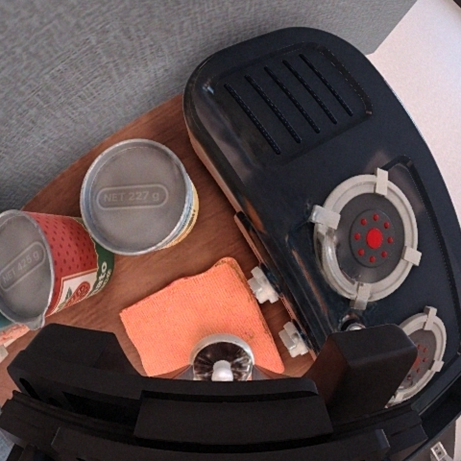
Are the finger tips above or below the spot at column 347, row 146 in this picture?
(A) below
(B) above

A

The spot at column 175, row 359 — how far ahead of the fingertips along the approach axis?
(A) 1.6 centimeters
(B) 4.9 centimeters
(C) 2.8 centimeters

C

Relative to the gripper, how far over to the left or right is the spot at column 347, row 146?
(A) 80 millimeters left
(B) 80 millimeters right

B

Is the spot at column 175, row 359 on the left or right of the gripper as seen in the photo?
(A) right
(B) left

B

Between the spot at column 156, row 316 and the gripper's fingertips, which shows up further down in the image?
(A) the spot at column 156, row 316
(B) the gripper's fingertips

B

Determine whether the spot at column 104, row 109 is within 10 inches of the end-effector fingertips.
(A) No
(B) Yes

B

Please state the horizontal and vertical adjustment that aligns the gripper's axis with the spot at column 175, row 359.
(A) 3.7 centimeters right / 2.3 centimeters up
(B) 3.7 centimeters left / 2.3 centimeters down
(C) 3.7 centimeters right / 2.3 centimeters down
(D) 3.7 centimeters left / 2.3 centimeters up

B

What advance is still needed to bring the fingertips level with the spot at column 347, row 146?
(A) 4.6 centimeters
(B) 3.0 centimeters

A

